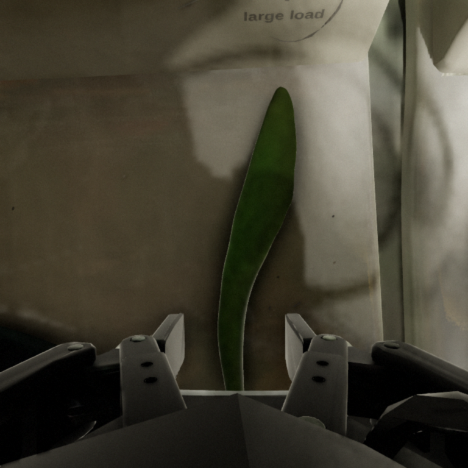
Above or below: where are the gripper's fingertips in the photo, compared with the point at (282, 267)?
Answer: Below.
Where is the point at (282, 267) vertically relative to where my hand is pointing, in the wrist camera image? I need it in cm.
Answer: Up 3.0 cm.
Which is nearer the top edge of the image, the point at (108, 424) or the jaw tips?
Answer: The jaw tips.
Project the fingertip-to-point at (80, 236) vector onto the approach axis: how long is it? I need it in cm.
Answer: Approximately 0.7 cm.
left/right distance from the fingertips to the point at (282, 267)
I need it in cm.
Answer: Right 2.4 cm.
